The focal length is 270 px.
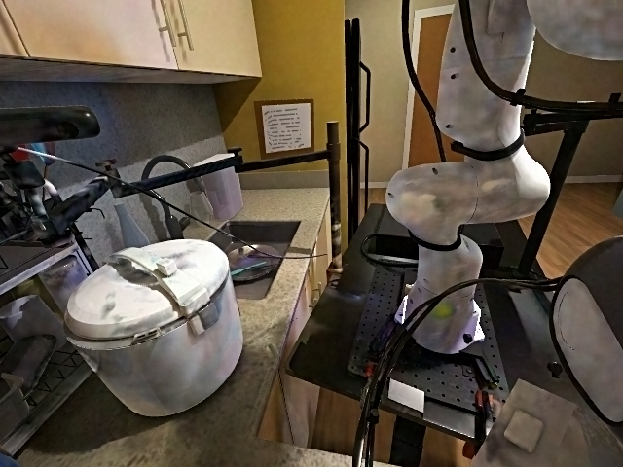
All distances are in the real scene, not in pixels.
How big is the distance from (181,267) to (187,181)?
875 millimetres

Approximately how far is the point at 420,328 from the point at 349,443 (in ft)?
3.159

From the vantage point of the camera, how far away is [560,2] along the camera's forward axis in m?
0.180

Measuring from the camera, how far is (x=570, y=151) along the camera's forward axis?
667 millimetres

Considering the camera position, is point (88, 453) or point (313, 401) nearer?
point (88, 453)

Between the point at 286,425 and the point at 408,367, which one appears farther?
the point at 286,425

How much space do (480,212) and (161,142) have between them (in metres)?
1.116

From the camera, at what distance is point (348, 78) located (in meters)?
1.327

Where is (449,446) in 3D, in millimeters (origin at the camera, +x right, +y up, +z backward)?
(591, -922, -1188)

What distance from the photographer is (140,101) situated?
95.0cm

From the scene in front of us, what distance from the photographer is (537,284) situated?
24.1 cm

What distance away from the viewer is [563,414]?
19.6 cm

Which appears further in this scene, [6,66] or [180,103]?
[180,103]

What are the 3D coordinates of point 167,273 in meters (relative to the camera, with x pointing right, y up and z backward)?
(-0.223, -0.063, -0.406)

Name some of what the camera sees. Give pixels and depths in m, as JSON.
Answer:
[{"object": "grey bottle", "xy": [136, 236], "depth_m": 0.819}, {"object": "large white lidded pot", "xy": [184, 343], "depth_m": 0.413}, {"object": "translucent grey cup", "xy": [24, 313], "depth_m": 0.517}]

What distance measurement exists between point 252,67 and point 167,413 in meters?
1.331

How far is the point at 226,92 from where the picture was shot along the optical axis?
141.8cm

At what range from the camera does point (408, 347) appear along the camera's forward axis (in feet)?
2.075
